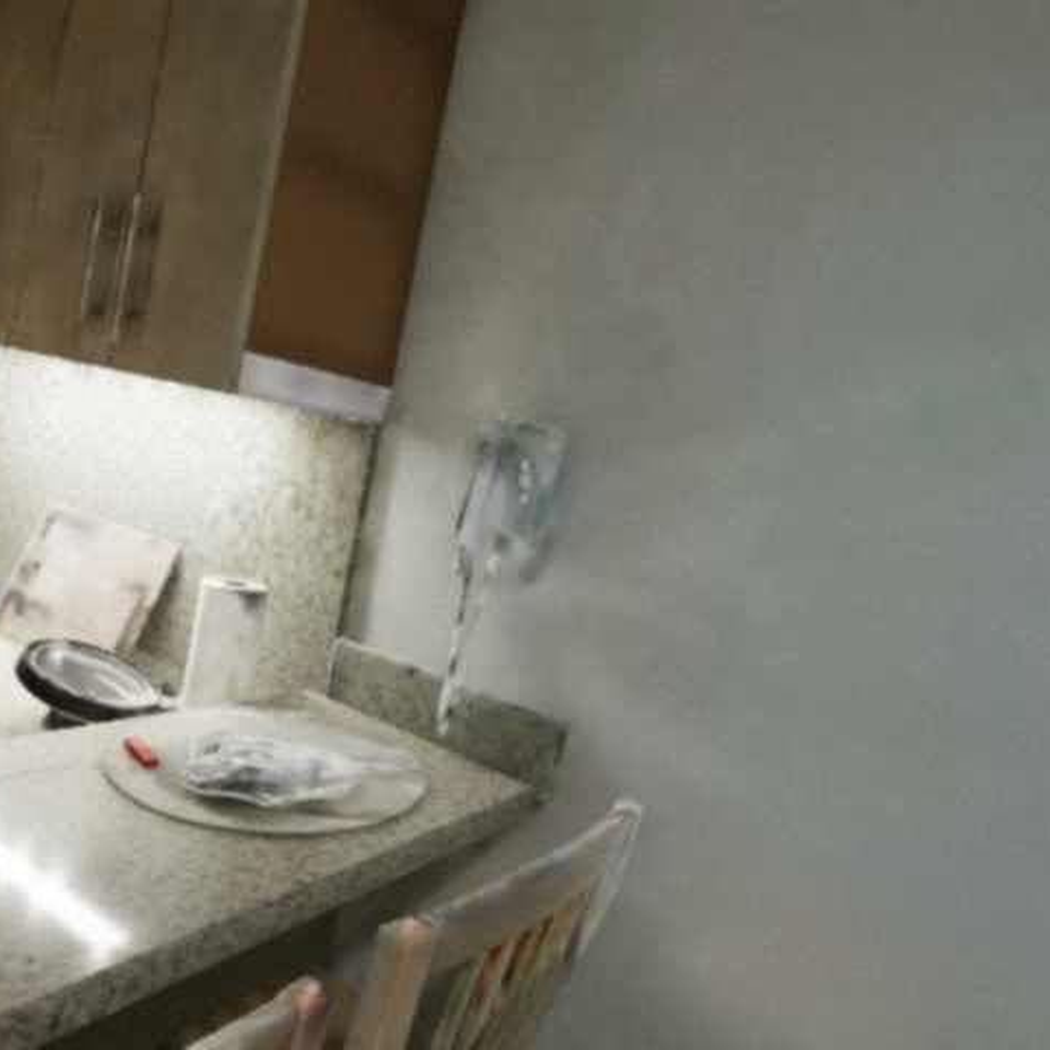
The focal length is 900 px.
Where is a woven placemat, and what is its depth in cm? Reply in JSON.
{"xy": [381, 784], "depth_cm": 120.7}
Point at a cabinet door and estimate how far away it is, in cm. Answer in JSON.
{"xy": [189, 257], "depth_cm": 129.9}
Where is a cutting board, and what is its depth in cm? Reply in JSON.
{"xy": [103, 589], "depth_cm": 179.7}
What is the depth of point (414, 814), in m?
1.14
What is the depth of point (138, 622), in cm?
171.8
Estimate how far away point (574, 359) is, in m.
1.34
